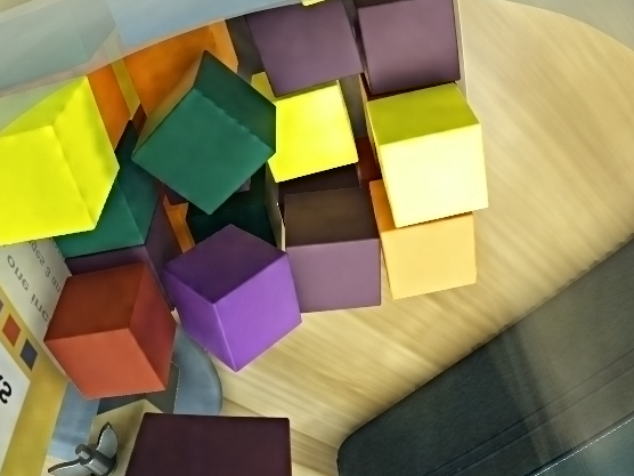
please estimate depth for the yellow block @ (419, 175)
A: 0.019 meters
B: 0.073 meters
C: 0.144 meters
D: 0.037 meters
C: 0.144 meters
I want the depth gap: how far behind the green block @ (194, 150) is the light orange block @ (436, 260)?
0.025 meters.
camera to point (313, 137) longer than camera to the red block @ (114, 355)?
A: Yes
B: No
A: Yes
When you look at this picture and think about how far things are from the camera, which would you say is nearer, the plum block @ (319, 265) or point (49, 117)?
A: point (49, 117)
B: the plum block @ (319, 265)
A: point (49, 117)
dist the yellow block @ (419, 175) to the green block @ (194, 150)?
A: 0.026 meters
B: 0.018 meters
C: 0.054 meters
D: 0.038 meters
C: 0.054 meters
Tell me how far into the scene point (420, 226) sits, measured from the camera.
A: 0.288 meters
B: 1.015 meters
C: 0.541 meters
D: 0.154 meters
D: 0.154 meters
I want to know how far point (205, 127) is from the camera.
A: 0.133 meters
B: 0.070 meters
A: 0.133 meters
